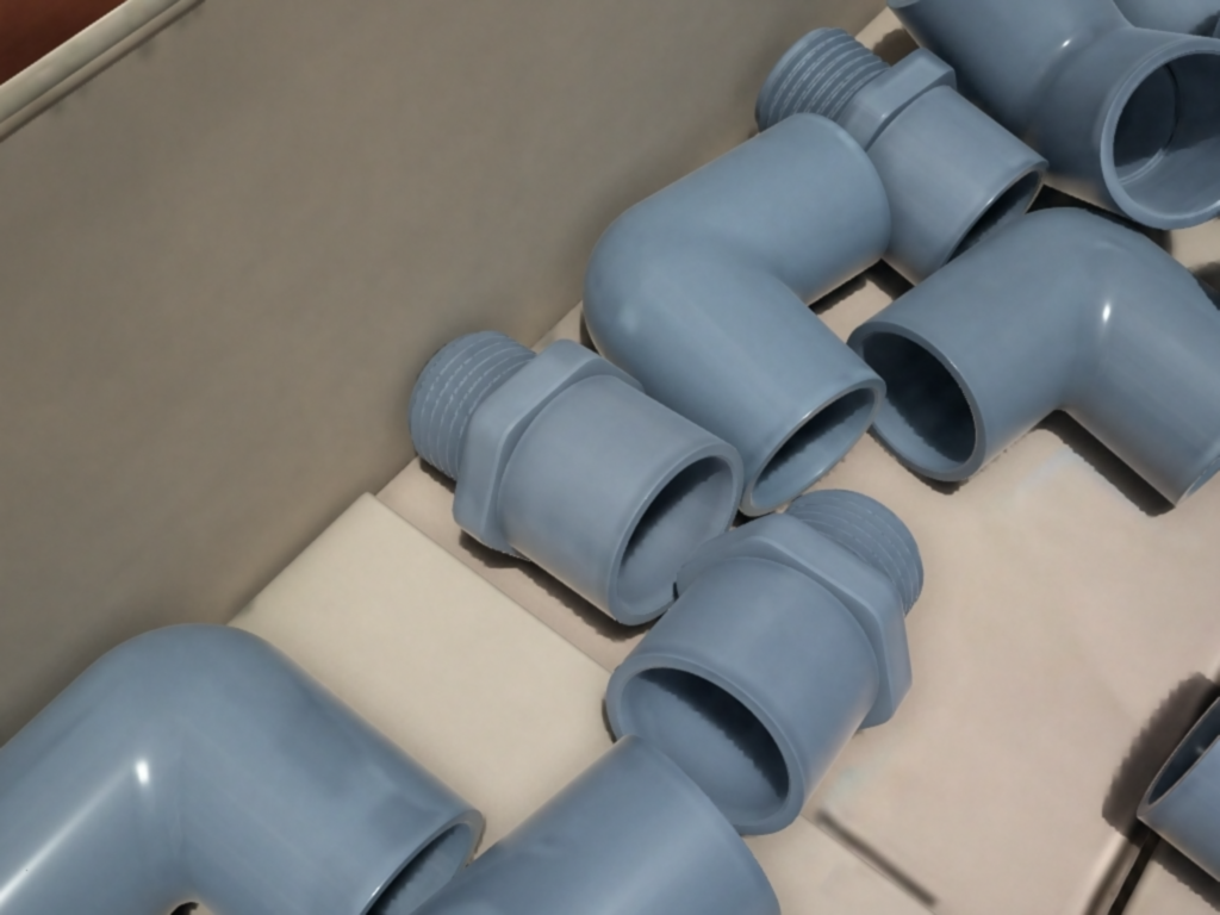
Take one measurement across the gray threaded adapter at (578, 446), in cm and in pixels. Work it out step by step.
Actual size ≈ 2.8 cm
Opposite edges: (507, 553), (626, 374)
Size in the image = sqrt((626 - 507)^2 + (553 - 374)^2) = 215 px
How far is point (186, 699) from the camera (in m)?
0.138
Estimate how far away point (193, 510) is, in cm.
14.9
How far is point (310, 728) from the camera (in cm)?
13.9
